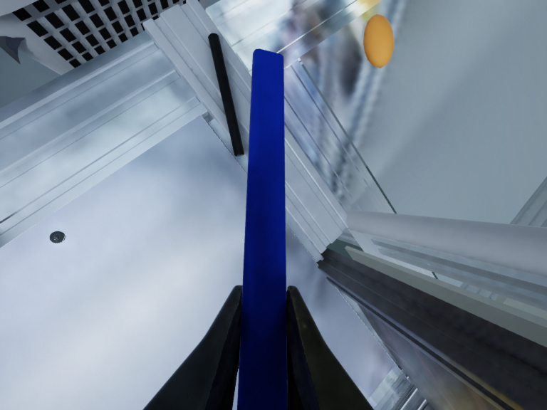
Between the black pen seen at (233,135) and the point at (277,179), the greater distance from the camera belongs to the black pen seen at (233,135).
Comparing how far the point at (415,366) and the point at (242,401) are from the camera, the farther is the point at (415,366).
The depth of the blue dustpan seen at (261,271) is 8.0 cm.
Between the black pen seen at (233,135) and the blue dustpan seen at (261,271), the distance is 16.1 cm.
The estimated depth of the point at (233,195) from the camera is 21.3 cm.
